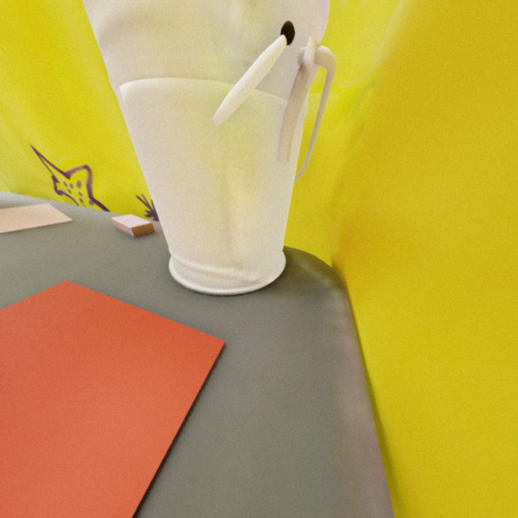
**Question:** Along its longest axis, how long is the pink eraser?
**Answer:** End to end, the pink eraser spans about 1.8 in.

**Question:** Could you tell me how far apart the pink envelope located at (52, 217) and the white bucket located at (211, 146) really are?
**Answer:** Measured point to point, the pink envelope located at (52, 217) and the white bucket located at (211, 146) are 10.2 in apart.

**Question:** Which sits in front relative to the camera, the pink eraser or the white bucket?
**Answer:** When the pink eraser and the white bucket are compared by distance to the camera, the closer is the white bucket.

